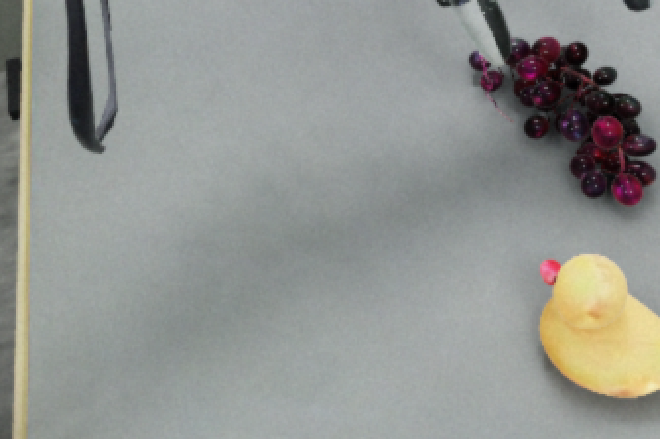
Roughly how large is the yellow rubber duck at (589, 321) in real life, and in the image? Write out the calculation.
True span ≈ 8.7 cm
Edge pixels: (541, 264), (650, 391)
Span in pixels = sqrt((650 - 541)^2 + (391 - 264)^2) = 167 px
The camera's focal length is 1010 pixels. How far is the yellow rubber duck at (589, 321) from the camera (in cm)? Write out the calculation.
Depth = focal length * true span / span in pixels = 1010 * 8.7 / 167 = 52.6 cm
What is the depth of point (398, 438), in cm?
55.0
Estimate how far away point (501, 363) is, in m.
0.577
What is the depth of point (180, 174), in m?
0.701
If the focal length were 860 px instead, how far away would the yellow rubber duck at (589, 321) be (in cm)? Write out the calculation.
Depth = focal length * true span / span in pixels = 860 * 8.7 / 167 = 44.8 cm
